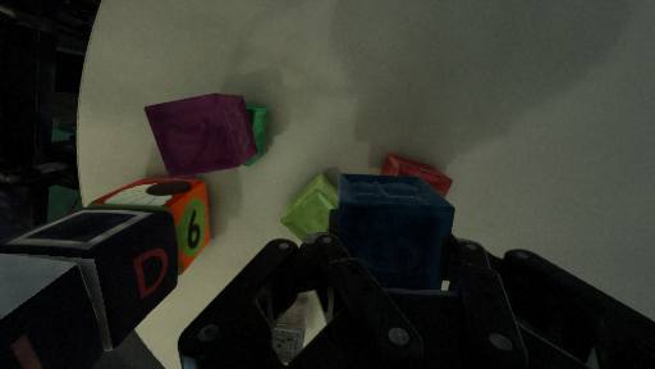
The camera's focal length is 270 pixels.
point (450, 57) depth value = 274 mm
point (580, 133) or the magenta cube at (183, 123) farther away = point (580, 133)
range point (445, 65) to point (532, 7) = 93 mm
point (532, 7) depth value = 259 mm
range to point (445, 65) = 276 mm
